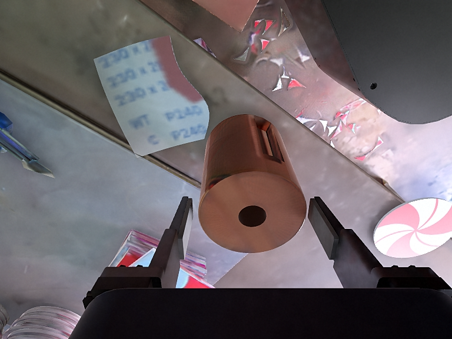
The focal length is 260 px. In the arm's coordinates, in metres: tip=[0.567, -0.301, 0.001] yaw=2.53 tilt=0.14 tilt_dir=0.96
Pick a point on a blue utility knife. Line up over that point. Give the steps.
Blue utility knife: pixel (26, 158)
Spot straight below the gripper: (244, 156)
Offset right in the picture ≈ -0.208 m
Offset up in the picture ≈ 0.013 m
Picture right, in the arm's axes = (cos(yaw), sin(yaw)) = (cos(2.53), sin(2.53)) = (-0.819, 0.574)
Picture up, in the arm's axes = (-sin(yaw), cos(yaw)) = (-0.574, -0.819)
Move = offset right × picture right + offset up × picture up = -0.208 × (-0.819, 0.574) + 0.013 × (-0.574, -0.819) = (0.163, -0.130) m
New position = tip + move = (0.567, -0.301) + (0.163, -0.130) = (0.730, -0.431) m
Length of the move = √(0.163² + (-0.130)²) = 0.208 m
Lined up already (within 0.02 m)? 0.208 ≥ 0.02, so no
